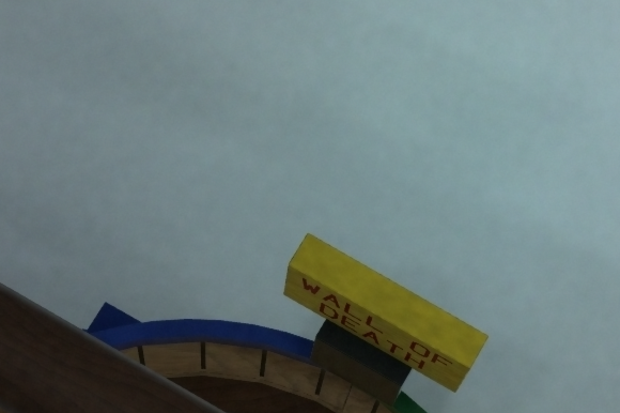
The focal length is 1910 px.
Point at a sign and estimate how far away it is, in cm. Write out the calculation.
Pixel: (397, 324)
Endpoints: (285, 282), (461, 383)
Apparent size = sqrt((461 - 285)^2 + (383 - 282)^2) = 203 px
Actual size ≈ 5.4 cm
Depth = focal length * actual size / apparent size = 1910 * 5.4 / 203 = 50.8 cm
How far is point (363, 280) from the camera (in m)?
0.493
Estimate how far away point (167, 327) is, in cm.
53.9
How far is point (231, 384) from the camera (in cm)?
59.6
